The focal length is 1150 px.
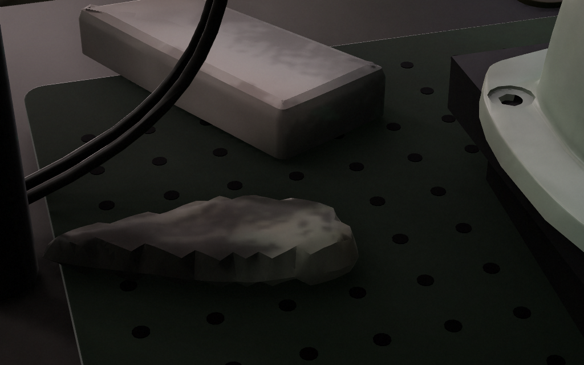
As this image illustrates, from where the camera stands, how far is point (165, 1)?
0.534 m

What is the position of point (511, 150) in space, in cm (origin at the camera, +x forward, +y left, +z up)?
(38.9, -7.4, 1.1)

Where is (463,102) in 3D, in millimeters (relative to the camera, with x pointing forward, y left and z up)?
(449, -67, 31)

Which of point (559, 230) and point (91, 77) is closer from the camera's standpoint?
point (559, 230)

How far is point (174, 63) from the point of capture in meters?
0.491

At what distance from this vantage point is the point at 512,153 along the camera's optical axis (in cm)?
38.8

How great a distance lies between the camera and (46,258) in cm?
40.3

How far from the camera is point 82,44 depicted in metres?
0.540

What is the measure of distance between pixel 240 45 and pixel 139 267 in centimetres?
13.6

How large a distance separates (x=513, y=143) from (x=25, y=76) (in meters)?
0.268

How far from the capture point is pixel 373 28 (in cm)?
60.1

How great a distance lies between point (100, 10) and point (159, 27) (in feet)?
0.110

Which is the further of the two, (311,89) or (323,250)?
(311,89)

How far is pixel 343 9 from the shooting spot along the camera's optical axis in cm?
62.0

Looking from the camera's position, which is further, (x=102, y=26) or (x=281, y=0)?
(x=281, y=0)

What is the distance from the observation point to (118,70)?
0.525 metres

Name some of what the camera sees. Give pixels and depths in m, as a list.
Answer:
- white rectangular block (294,74): 0.476 m

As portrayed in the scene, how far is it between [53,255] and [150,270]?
0.117 ft
